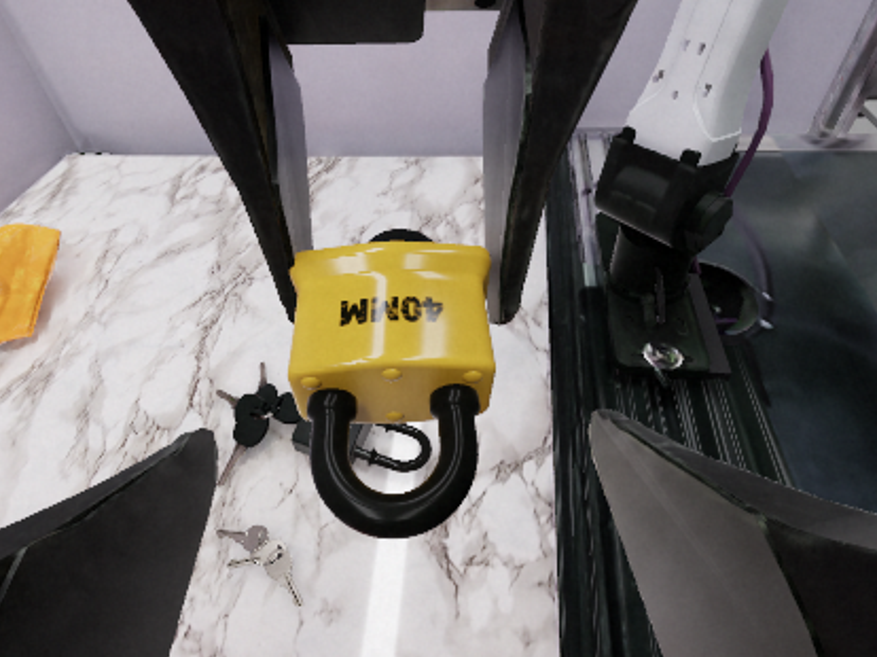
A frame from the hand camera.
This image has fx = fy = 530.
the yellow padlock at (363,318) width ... 0.043 m
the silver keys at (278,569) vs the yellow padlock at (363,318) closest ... the yellow padlock
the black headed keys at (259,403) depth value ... 0.425 m
